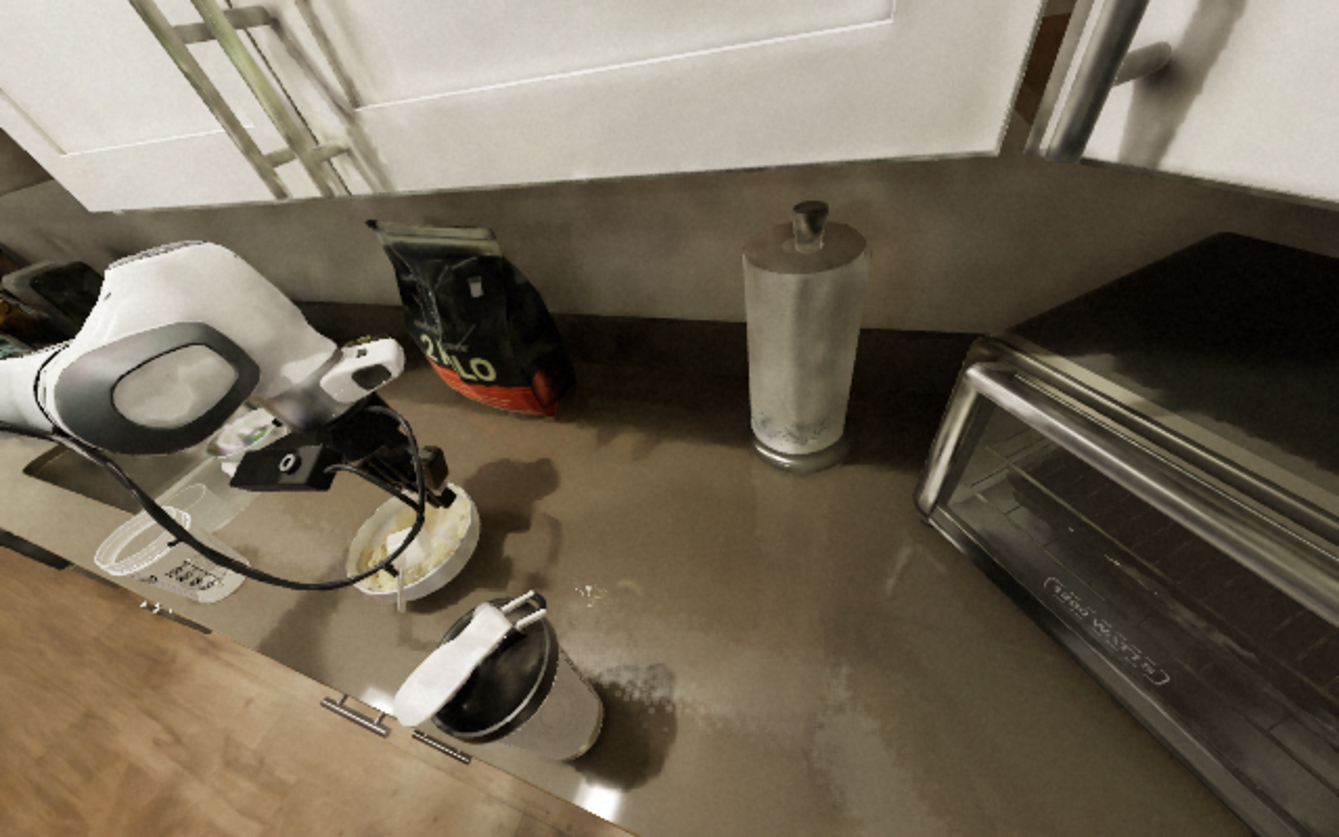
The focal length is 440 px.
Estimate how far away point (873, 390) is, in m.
0.72
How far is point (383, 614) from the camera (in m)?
0.58
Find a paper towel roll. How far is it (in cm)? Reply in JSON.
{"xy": [821, 270], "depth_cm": 43.0}
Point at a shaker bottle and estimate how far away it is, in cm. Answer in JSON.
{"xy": [572, 693], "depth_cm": 37.7}
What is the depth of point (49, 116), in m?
0.44
